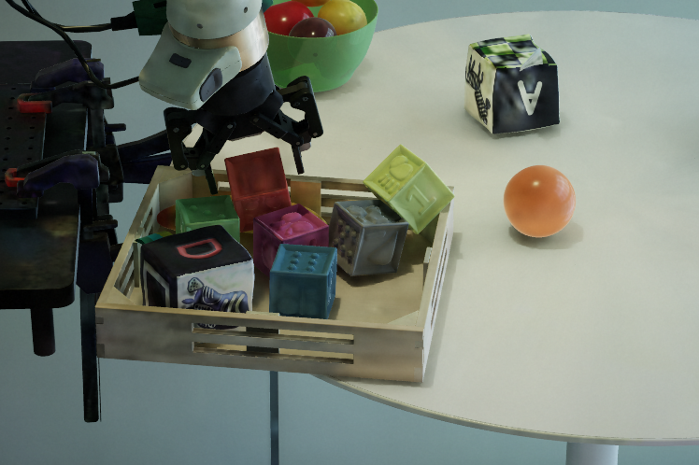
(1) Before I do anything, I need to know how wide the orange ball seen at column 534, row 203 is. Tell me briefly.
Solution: 0.07 m
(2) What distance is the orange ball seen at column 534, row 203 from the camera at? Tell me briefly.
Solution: Around 2.55 m.
